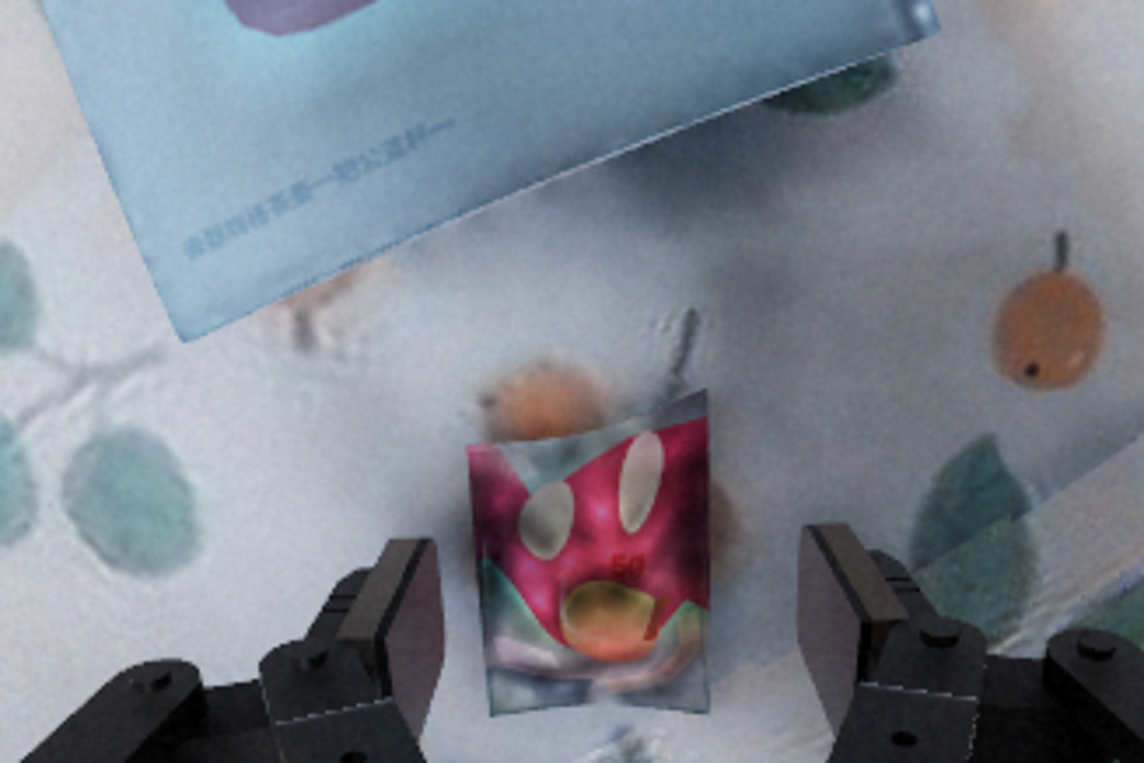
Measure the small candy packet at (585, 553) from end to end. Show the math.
Real size: about 4.2 cm
Endpoints: (475, 555), (710, 551)
Size in pixels = sqrt((710 - 475)^2 + (555 - 551)^2) = 235 px
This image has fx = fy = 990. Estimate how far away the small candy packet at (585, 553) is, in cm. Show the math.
Distance = focal length * real size / size in pixels = 990 * 4.2 / 235 = 17.7 cm
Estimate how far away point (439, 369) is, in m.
0.171
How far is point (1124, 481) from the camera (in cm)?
17.5
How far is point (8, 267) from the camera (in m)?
0.167
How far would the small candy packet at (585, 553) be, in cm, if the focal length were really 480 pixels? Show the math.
Distance = focal length * real size / size in pixels = 480 * 4.2 / 235 = 8.6 cm
